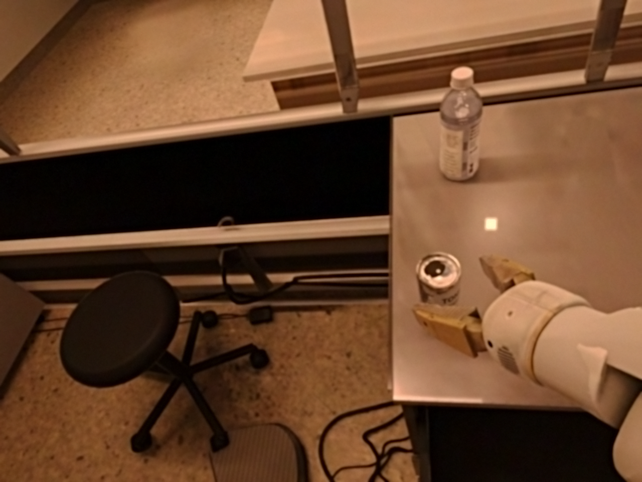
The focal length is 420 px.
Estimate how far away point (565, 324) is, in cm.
34.6
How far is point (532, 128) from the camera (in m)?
0.806
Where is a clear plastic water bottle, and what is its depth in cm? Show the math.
Pixel: (461, 134)
Endpoints: (440, 133), (479, 133)
Apparent span = 479 − 440 = 39 px
True span ≈ 6.2 cm
Depth = focal length × true span ÷ apparent span = 420 × 6.2 ÷ 39 = 66.8 cm
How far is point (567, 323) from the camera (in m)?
0.346
